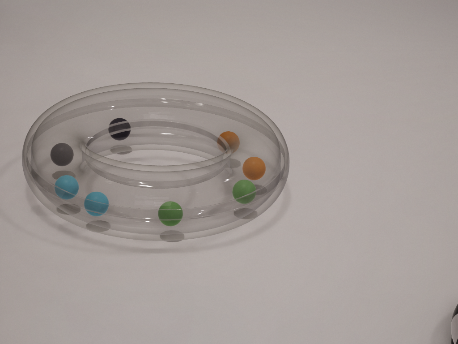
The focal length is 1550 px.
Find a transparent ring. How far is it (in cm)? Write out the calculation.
Location: (229, 181)
Edge pixels: (22, 161), (289, 161)
Span in pixels = 289 − 22 = 267 px
Physical span ≈ 8.2 cm
Depth = focal length × physical span ÷ span in pixels = 1550 × 8.2 ÷ 267 = 47.6 cm
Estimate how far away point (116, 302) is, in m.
0.435
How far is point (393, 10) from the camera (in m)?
0.660
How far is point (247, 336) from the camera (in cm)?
42.2
